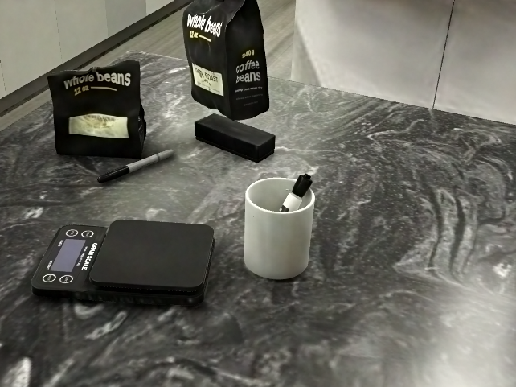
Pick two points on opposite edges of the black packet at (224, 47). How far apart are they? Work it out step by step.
Actual size ≈ 16.2 cm
Edge pixels: (220, 2), (231, 119)
Size in the image = √((231 - 220)² + (119 - 2)²) = 118 px
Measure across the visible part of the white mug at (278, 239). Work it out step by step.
Actual size ≈ 12.3 cm
Edge pixels: (278, 279), (280, 177)
Size in the image = √((280 - 278)² + (279 - 177)²) = 102 px
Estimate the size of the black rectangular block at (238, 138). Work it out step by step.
Actual size ≈ 13.5 cm
Edge pixels: (194, 122), (273, 151)
Size in the image = √((273 - 194)² + (151 - 122)²) = 84 px
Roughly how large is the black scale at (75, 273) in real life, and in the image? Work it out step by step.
Actual size ≈ 20.0 cm
Edge pixels: (43, 255), (211, 266)
Size in the image = √((211 - 43)² + (266 - 255)²) = 168 px
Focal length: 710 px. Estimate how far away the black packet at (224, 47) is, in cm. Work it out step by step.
Depth = focal length · actual size / size in the image = 710 · 16.2 / 118 = 97.5 cm
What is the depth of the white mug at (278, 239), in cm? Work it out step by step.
Depth = focal length · actual size / size in the image = 710 · 12.3 / 102 = 85.6 cm
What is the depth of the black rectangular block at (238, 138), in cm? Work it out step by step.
Depth = focal length · actual size / size in the image = 710 · 13.5 / 84 = 114.1 cm
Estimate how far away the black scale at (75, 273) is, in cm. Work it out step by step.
Depth = focal length · actual size / size in the image = 710 · 20.0 / 168 = 84.5 cm
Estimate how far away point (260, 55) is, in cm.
101.7
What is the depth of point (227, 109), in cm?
102.4
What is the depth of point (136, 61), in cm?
101.0
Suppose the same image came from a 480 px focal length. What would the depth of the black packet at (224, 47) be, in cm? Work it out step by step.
Depth = focal length · actual size / size in the image = 480 · 16.2 / 118 = 65.9 cm
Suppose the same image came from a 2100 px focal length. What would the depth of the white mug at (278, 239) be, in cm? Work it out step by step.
Depth = focal length · actual size / size in the image = 2100 · 12.3 / 102 = 253.2 cm
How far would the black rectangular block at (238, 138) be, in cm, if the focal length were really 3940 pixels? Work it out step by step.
Depth = focal length · actual size / size in the image = 3940 · 13.5 / 84 = 633.2 cm
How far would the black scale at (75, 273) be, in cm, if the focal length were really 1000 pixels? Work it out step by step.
Depth = focal length · actual size / size in the image = 1000 · 20.0 / 168 = 119.0 cm
